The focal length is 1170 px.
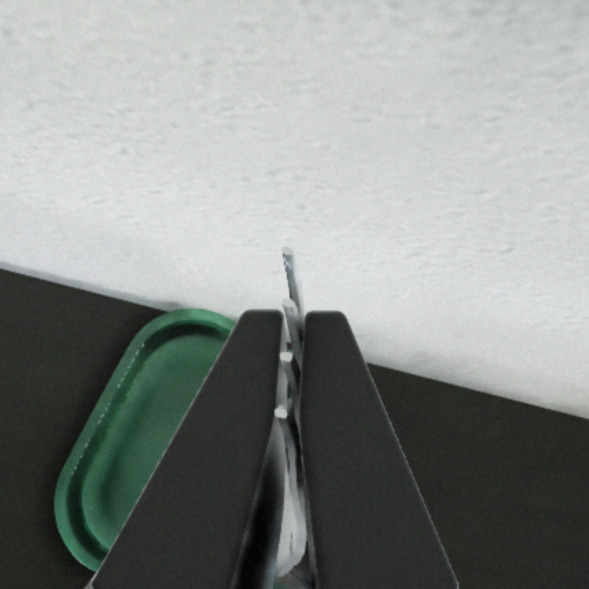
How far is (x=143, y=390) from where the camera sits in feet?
1.307

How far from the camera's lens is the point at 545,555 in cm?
42.5

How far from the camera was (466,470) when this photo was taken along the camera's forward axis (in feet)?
1.391

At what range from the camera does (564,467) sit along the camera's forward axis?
1.419 feet

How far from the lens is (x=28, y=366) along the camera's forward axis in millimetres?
396

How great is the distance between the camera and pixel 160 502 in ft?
0.328

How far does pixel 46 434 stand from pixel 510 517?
16.4 centimetres

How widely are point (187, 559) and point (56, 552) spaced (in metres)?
0.306

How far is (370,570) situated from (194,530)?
0.015 metres

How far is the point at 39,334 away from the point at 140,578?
31.3 cm

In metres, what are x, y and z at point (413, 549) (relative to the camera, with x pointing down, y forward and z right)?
(0.020, 0.095, 0.010)

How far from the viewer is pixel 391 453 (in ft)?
0.338

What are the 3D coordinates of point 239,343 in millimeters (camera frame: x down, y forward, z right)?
(5, 114, -5)

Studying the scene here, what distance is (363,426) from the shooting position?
4.15 inches

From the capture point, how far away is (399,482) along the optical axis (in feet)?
0.330

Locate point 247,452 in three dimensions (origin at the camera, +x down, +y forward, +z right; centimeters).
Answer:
(1.4, 10.4, -0.4)
